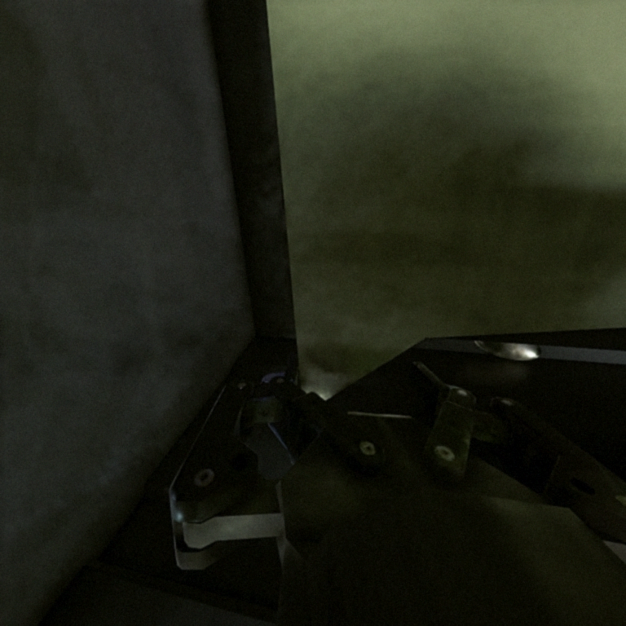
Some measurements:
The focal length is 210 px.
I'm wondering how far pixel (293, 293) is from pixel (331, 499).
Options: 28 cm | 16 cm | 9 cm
9 cm
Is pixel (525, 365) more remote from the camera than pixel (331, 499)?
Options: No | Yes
Yes
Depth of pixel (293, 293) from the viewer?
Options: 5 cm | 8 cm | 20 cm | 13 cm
13 cm
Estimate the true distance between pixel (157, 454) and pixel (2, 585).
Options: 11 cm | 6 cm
6 cm
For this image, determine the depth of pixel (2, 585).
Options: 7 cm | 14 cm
7 cm
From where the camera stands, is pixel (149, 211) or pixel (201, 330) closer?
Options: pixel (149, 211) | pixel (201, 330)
pixel (149, 211)
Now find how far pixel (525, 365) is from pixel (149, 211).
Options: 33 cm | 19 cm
33 cm
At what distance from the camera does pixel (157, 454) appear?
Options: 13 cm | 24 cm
13 cm
